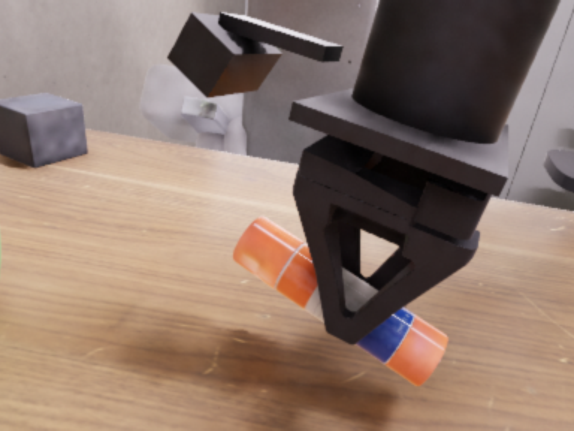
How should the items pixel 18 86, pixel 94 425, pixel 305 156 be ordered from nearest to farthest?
1. pixel 305 156
2. pixel 94 425
3. pixel 18 86

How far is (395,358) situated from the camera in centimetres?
19.3

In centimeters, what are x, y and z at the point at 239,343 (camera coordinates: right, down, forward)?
(-2.5, 6.9, 24.2)

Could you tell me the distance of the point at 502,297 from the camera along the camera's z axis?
0.302 meters

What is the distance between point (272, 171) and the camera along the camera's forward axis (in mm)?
462

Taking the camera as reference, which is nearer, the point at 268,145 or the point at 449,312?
the point at 449,312

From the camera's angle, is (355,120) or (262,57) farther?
(262,57)

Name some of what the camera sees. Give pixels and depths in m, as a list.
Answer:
- orange cylinder (266, 258): 0.207 m
- grey block (18, 123): 0.396 m
- orange glue stick (410, 356): 0.191 m

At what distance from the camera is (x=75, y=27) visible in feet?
4.394

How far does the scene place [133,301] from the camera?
26.4 cm

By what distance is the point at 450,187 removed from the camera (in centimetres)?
14.1

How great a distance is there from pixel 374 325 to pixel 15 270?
0.733ft

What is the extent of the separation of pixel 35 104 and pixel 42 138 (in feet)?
0.114

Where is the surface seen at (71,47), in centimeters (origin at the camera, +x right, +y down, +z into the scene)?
(-63.0, -49.2, 133.5)

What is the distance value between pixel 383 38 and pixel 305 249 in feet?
0.331

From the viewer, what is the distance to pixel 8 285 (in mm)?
267

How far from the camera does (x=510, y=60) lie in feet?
0.442

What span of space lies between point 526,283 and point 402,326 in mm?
178
